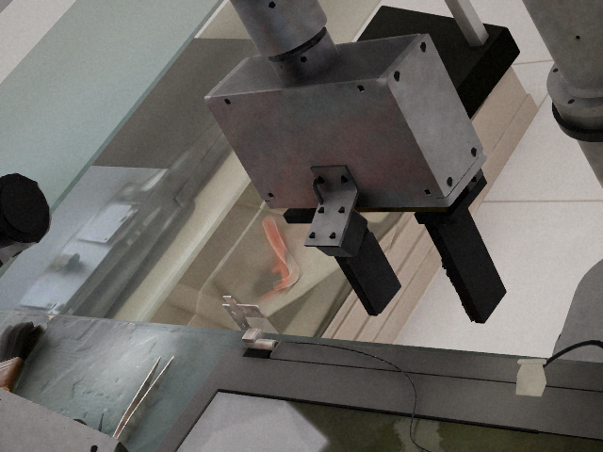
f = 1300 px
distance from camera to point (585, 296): 5.1 feet
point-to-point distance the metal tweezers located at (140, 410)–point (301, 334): 3.9 feet
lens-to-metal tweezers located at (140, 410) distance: 3.0 feet
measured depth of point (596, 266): 5.2 feet
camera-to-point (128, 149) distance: 7.5 feet
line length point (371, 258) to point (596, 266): 2.8 feet
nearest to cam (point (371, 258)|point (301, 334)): point (371, 258)
